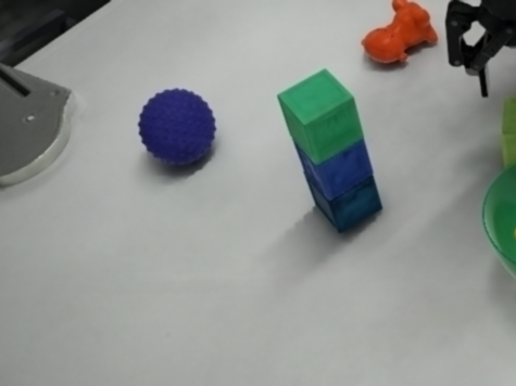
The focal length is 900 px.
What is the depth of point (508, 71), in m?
1.047
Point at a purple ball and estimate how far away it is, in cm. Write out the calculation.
Location: (179, 141)
Opposite edges: (139, 131), (214, 121)
Size in the image = √((214 - 139)² + (131 - 121)²) = 76 px
Actual size ≈ 8.4 cm
Depth = focal length · actual size / size in the image = 900 · 8.4 / 76 = 99.5 cm
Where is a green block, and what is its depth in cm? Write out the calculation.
Location: (338, 125)
Opposite edges: (302, 81), (341, 150)
Size in the image = √((341 - 302)² + (150 - 81)²) = 79 px
Actual size ≈ 7.5 cm
Depth = focal length · actual size / size in the image = 900 · 7.5 / 79 = 85.4 cm
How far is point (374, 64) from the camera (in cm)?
109.5
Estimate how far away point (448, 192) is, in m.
0.950
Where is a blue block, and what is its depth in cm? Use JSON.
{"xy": [339, 166], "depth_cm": 87.6}
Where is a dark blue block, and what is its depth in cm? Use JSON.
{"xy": [337, 213], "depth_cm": 91.6}
